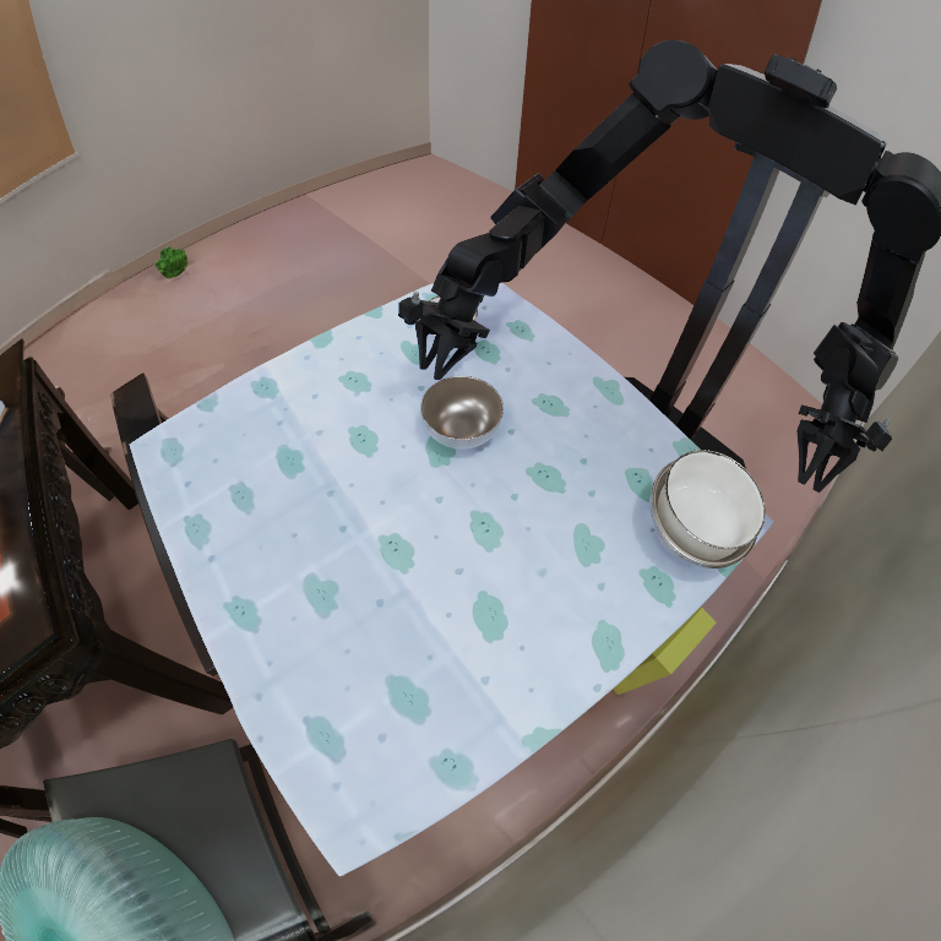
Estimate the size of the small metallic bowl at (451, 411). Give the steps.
Real size ≈ 13.0 cm
Edge pixels: (421, 412), (503, 412)
Apparent size = 503 − 421 = 82 px
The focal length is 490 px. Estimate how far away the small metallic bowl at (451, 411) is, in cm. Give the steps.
Distance = focal length × real size / apparent size = 490 × 13.0 / 82 = 77.7 cm
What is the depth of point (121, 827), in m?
0.669
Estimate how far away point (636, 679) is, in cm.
113.9
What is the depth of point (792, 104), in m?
0.434
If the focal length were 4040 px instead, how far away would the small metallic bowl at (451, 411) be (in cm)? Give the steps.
Distance = focal length × real size / apparent size = 4040 × 13.0 / 82 = 640.5 cm
